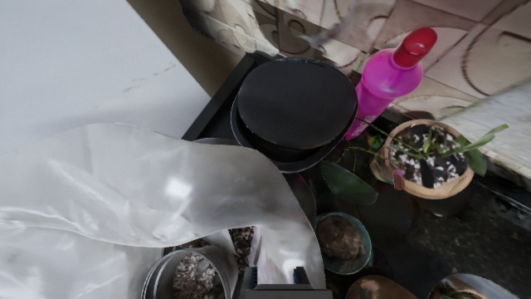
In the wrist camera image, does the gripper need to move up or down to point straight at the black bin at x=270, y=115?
The answer is up.
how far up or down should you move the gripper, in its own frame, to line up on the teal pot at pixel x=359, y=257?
The TCP, moving up or down in gripper coordinates to center on the teal pot at pixel x=359, y=257, needs to go 72 mm down.
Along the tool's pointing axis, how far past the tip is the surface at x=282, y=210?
17 mm more.
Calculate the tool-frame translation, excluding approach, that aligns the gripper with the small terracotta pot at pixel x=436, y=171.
The sideways and vertical offset from the gripper's axis to the small terracotta pot at pixel x=436, y=171 is 251 mm to the right and 75 mm up.
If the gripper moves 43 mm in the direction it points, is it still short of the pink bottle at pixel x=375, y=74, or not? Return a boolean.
True
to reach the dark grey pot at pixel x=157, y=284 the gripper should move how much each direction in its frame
It needs 145 mm to the left, 64 mm down and 91 mm forward.
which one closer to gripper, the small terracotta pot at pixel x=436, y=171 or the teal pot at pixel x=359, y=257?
That's the teal pot.
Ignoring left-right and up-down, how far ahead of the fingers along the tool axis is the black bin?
Close to 116 mm.
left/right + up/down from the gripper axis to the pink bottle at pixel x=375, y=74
The alignment correction needed for the pink bottle at pixel x=375, y=74 in the end effector's frame is 128 mm to the right and 198 mm up.
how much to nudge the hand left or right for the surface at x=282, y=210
8 mm to the right, approximately.
